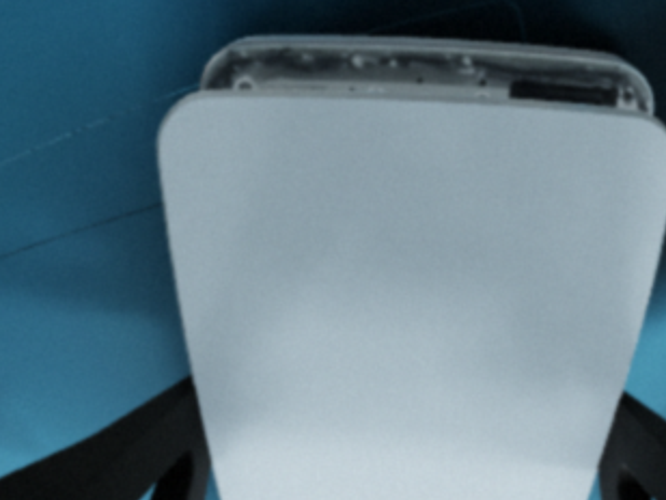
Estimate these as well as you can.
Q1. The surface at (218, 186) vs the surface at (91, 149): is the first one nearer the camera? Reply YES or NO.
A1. YES

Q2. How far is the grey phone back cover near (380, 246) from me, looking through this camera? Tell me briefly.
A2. Estimated at 9.1 cm.

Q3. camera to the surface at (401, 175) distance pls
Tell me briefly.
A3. Its depth is about 8.6 cm.

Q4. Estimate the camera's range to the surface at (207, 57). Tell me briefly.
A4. Roughly 10.8 cm from the viewpoint.

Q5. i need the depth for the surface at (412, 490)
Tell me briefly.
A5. Depth: 11.4 cm.

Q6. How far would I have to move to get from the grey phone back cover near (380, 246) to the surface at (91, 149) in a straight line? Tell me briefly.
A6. Approximately 6.5 cm.

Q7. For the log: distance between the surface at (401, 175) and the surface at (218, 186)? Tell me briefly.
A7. About 2.6 cm, straight-line.

